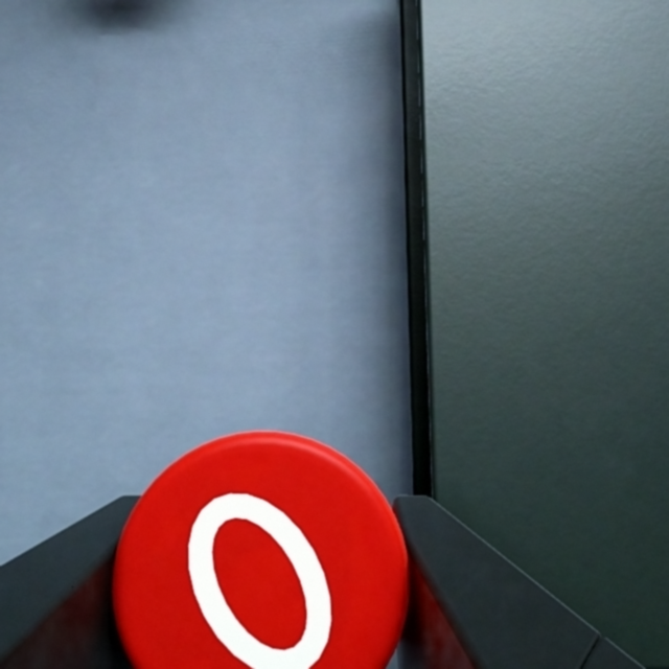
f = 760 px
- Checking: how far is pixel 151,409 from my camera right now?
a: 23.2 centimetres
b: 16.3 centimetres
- b
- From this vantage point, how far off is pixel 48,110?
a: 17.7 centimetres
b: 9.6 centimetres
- a
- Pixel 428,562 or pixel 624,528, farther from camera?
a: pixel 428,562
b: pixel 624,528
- b
